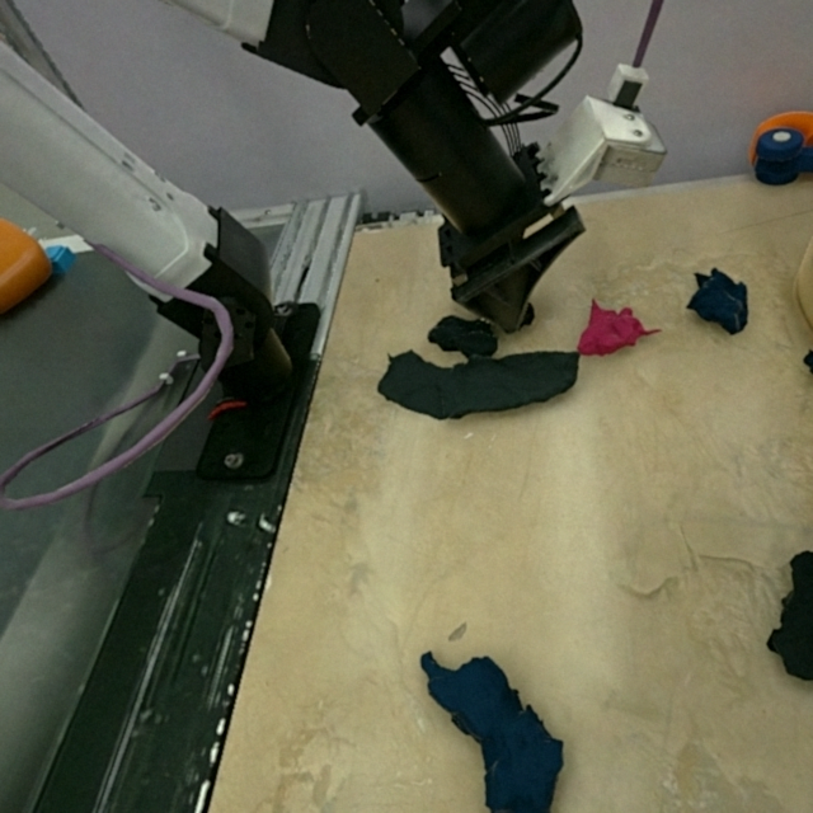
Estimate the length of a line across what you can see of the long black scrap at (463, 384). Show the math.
Real size ≈ 15.9 cm
Edge pixels: (377, 384), (573, 386)
Size in pixels = sqrt((573 - 377)^2 + (386 - 384)^2) = 196 px
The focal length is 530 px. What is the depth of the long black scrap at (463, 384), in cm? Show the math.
Depth = focal length * real size / size in pixels = 530 * 15.9 / 196 = 43.0 cm
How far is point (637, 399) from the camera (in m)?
0.400
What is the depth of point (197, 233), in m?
0.343
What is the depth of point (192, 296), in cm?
30.5
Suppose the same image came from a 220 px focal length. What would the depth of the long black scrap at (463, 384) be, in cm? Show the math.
Depth = focal length * real size / size in pixels = 220 * 15.9 / 196 = 17.8 cm
